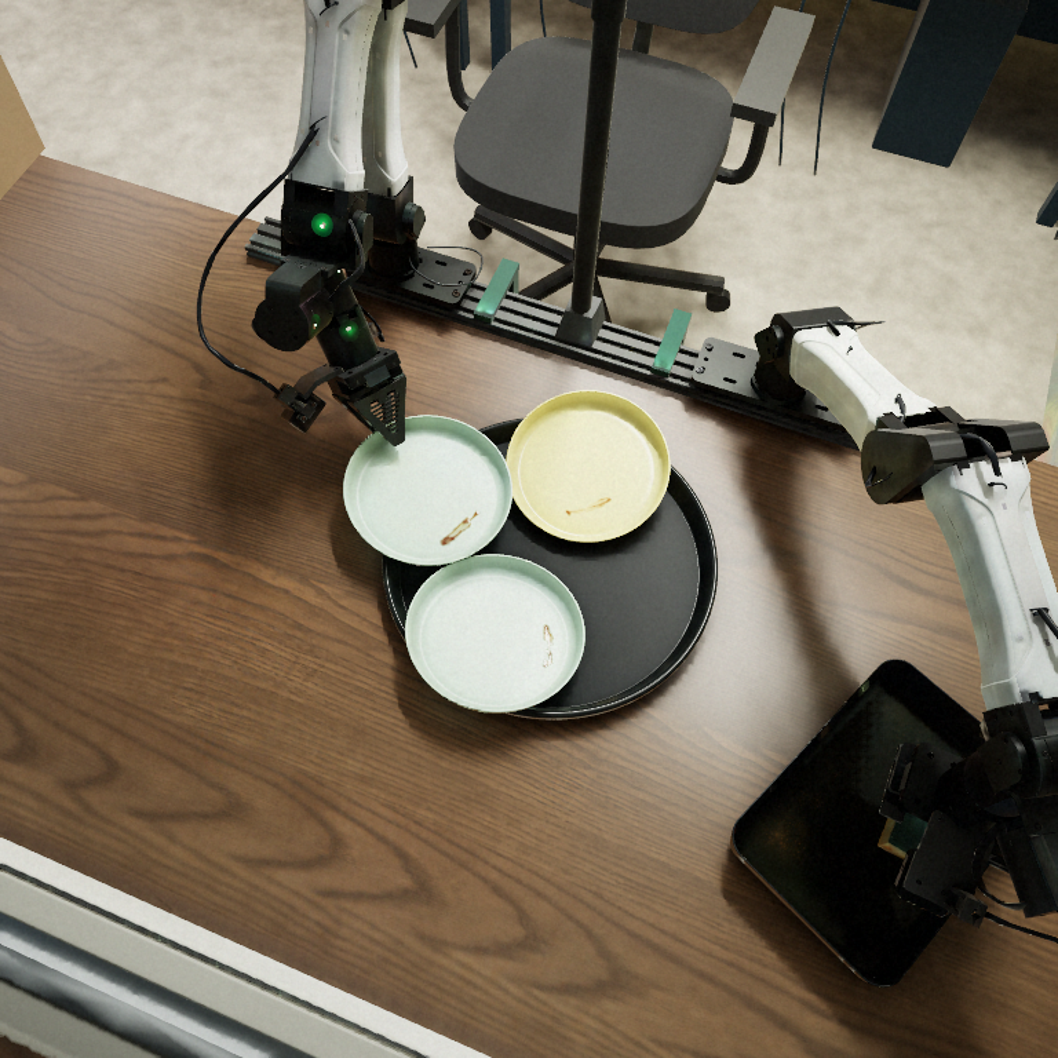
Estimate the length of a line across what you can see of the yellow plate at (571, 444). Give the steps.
Real size ≈ 18.2 cm
Edges: (574, 391), (604, 541)
Apparent size = √((604 - 574)² + (541 - 391)²) = 153 px
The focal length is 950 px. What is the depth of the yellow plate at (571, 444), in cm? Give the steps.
Depth = focal length · real size / apparent size = 950 · 18.2 / 153 = 113.0 cm
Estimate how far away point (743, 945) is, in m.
0.868
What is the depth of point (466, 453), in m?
1.084
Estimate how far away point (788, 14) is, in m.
1.578
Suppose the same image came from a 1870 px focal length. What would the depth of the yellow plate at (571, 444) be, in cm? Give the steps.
Depth = focal length · real size / apparent size = 1870 · 18.2 / 153 = 222.4 cm
